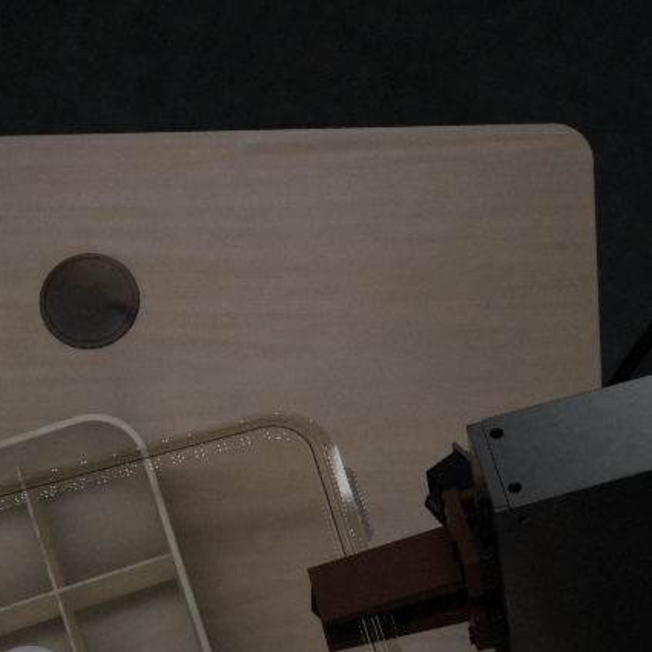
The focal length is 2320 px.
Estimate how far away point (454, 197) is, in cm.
116.2
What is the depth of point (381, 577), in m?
0.947
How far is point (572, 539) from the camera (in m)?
0.921
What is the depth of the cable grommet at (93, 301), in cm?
114.8
